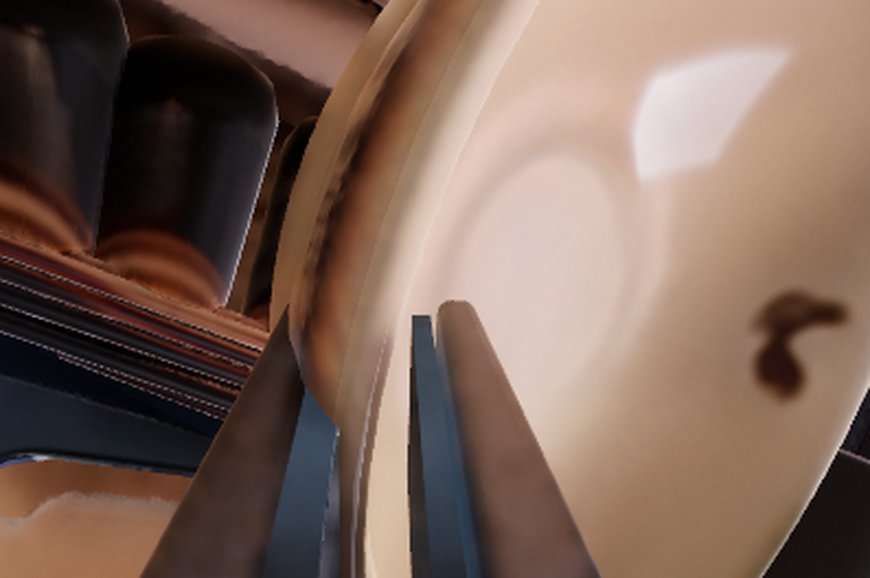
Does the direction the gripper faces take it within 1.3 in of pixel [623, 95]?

no

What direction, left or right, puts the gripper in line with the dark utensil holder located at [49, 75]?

left

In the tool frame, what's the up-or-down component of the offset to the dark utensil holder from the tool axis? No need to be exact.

1 in up

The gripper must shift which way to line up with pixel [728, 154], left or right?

right

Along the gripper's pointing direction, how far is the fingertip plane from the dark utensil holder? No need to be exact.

5 in

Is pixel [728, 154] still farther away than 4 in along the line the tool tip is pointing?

no

